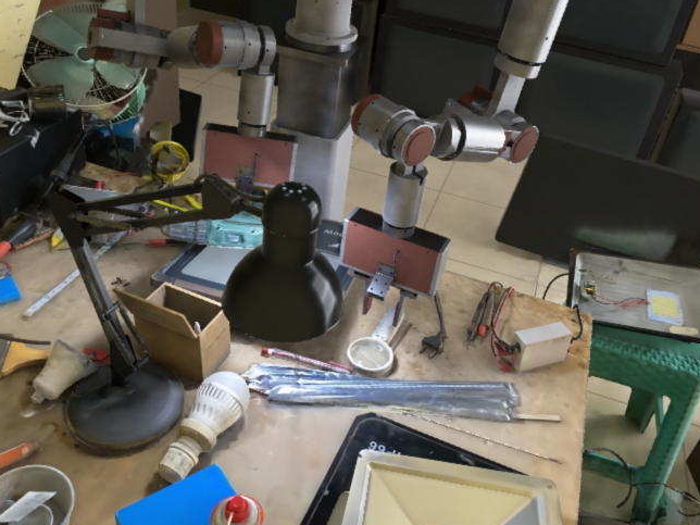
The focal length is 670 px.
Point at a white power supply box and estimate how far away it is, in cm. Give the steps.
Position in the image: (553, 342)
Edges: (499, 356), (571, 338)
Size in pixels = √((571 - 499)² + (356 - 338)²) = 74 px
Real size ≈ 12.7 cm
Distance = focal length · real size / size in pixels = 670 · 12.7 / 74 = 115.0 cm
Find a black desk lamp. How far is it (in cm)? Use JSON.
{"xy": [287, 269], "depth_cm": 64.2}
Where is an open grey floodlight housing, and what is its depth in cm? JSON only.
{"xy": [605, 295], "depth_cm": 161.8}
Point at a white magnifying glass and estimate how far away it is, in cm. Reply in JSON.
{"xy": [365, 361], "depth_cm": 104.5}
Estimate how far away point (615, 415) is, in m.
1.972
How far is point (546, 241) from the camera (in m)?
2.519
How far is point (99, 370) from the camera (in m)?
0.961
